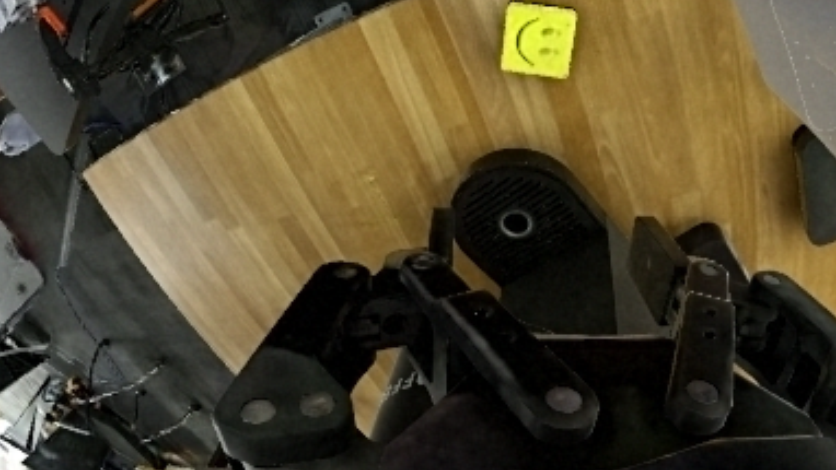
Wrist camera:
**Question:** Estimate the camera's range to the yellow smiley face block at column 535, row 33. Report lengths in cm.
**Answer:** 33.6 cm.

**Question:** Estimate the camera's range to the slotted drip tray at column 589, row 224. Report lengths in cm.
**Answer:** 40.7 cm.

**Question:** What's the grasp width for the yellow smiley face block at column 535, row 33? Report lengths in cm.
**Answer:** 4.9 cm.

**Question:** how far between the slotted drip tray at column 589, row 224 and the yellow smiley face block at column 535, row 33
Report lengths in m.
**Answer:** 0.166 m.

